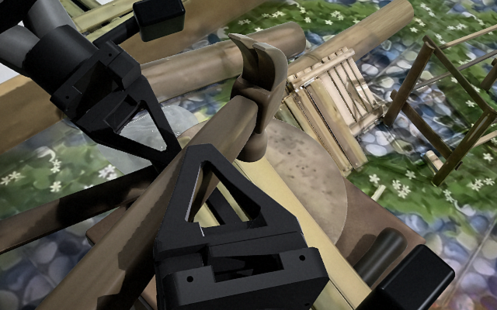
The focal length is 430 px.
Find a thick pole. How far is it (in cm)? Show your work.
Location: (363, 30)
Opposite edges: (343, 30), (360, 58)
Span in the image = sqrt((360 - 343)^2 + (58 - 30)^2) = 33 px
Physical span ≈ 8.2 cm
Distance from the camera = focal length * physical span / span in the image = 430 * 8.2 / 33 = 106.8 cm
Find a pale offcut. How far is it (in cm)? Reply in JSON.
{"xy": [436, 163], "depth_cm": 94.4}
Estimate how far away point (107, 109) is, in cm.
35.2
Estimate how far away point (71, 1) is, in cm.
92.8
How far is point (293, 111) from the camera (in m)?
0.89
